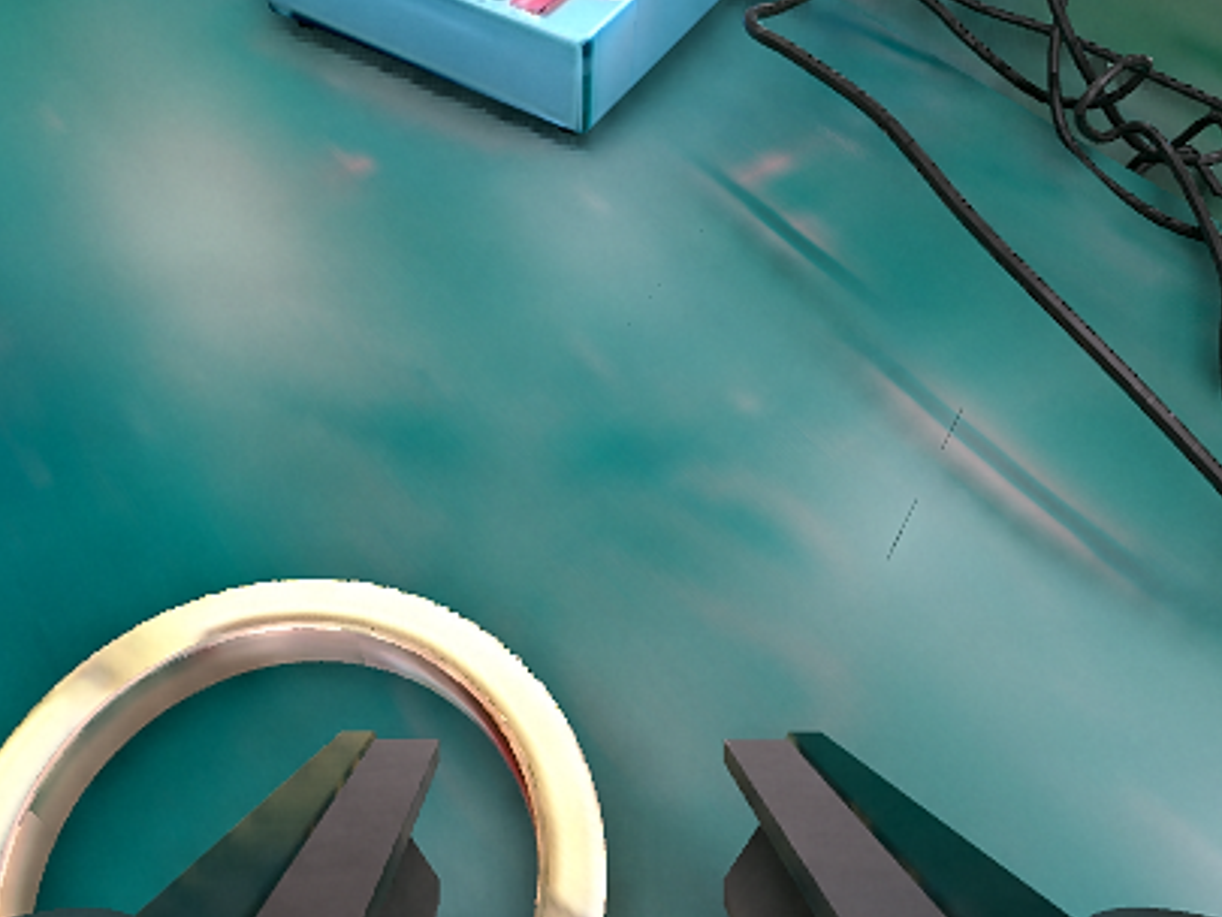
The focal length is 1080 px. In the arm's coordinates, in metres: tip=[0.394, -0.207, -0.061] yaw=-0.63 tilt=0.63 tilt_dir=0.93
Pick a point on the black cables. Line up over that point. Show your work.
Black cables: pixel (979, 227)
Spot straight below the gripper: (576, 892)
Error right in the image ≈ 0.067 m
Error up in the image ≈ 0.095 m
Image right, in the arm's axes = (cos(yaw), sin(yaw)) = (cos(-0.63), sin(-0.63)) = (0.808, -0.589)
Image up, in the arm's axes = (-sin(yaw), cos(yaw)) = (0.589, 0.808)
Move = error right * image right + error up * image up = 0.067 * (0.808, -0.589) + 0.095 * (0.589, 0.808) = (0.110, 0.037) m
New position = tip + move = (0.394, -0.207) + (0.110, 0.037) = (0.504, -0.170) m
Length of the move = sqrt(0.110^2 + 0.037^2) = 0.116 m
Lined up to begin with (within 0.02 m)? 0.116 >= 0.02, so no
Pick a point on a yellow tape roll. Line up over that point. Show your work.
Yellow tape roll: pixel (31, 779)
Spot straight below the gripper: (576, 892)
Error right in the image ≈ -0.080 m
Error up in the image ≈ 0.017 m
Image right, in the arm's axes = (cos(yaw), sin(yaw)) = (cos(-0.63), sin(-0.63)) = (0.808, -0.589)
Image up, in the arm's axes = (-sin(yaw), cos(yaw)) = (0.589, 0.808)
Move = error right * image right + error up * image up = -0.080 * (0.808, -0.589) + 0.017 * (0.589, 0.808) = (-0.055, 0.061) m
New position = tip + move = (0.394, -0.207) + (-0.055, 0.061) = (0.339, -0.146) m
Length of the move = sqrt((-0.055)^2 + 0.061^2) = 0.082 m
Lined up to begin with (within 0.02 m)? 0.082 >= 0.02, so no
